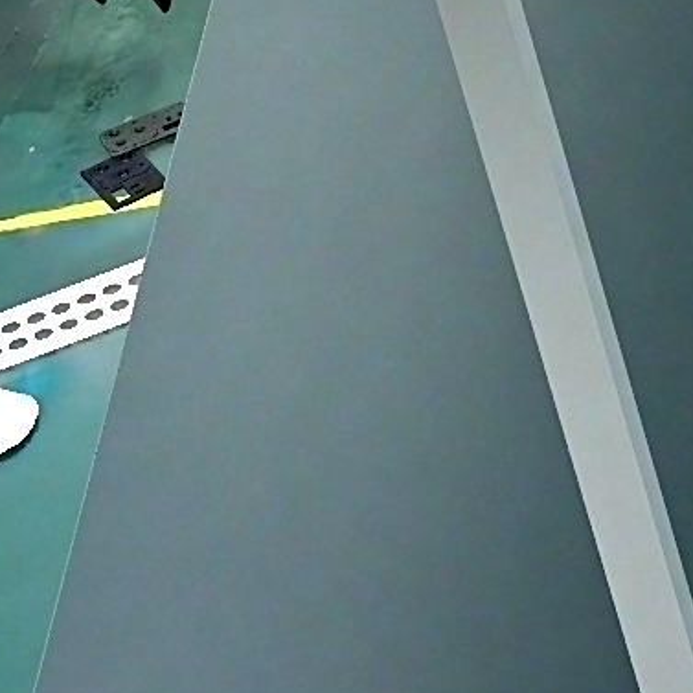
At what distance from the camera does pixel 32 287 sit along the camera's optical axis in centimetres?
441.6

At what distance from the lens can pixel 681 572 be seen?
320.3 centimetres

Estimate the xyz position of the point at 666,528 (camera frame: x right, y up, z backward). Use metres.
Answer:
(0.178, -0.101, -3.181)

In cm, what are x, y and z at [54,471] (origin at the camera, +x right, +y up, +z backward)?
(-21.4, -9.2, -419.4)

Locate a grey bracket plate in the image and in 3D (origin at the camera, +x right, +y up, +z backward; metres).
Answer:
[146,138], at (-0.159, 0.165, -4.543)

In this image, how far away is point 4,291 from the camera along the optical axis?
4422 mm

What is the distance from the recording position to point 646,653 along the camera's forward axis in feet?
10.513

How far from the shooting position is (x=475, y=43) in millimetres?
2986

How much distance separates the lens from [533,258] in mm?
3060

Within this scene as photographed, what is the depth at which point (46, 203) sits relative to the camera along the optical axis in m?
4.516

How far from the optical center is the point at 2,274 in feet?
14.578

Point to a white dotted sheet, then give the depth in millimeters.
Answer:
[22,328], 4366 millimeters
